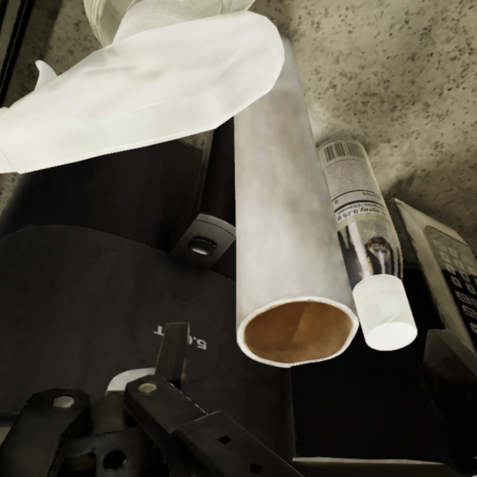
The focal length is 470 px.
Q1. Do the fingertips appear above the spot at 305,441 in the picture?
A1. yes

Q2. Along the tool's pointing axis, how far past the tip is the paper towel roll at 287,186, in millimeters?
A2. 63mm

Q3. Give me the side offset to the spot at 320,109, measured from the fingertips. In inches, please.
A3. right: 2.4in

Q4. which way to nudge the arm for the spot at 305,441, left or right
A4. right

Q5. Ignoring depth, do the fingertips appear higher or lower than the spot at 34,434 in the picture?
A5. higher

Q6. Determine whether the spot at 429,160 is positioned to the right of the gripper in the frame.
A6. yes

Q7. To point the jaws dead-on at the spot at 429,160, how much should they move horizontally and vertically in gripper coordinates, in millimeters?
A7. right: 178mm / up: 40mm

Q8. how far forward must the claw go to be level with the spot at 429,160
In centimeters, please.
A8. 30.9cm

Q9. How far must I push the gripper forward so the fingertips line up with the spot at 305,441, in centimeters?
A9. 22.9cm

